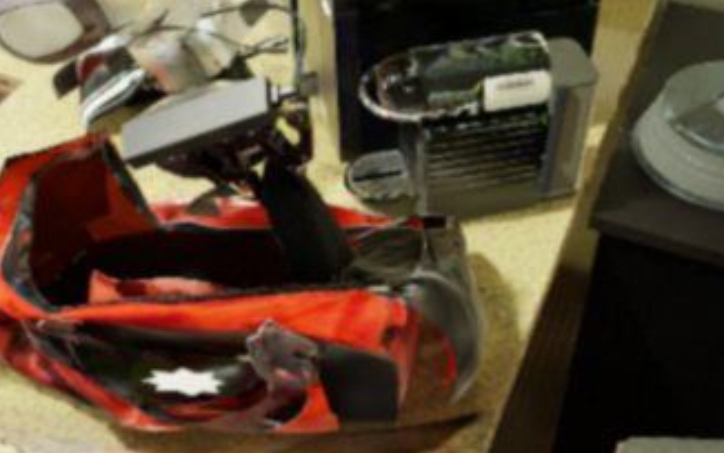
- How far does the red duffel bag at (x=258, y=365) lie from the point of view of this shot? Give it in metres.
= 0.869
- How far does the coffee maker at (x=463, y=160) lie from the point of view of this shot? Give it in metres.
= 1.173
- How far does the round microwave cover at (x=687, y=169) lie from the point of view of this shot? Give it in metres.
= 1.289
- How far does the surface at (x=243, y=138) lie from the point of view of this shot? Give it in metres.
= 0.911
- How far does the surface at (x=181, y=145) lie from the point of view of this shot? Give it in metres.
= 0.799
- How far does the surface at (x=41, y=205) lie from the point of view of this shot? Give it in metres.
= 1.102
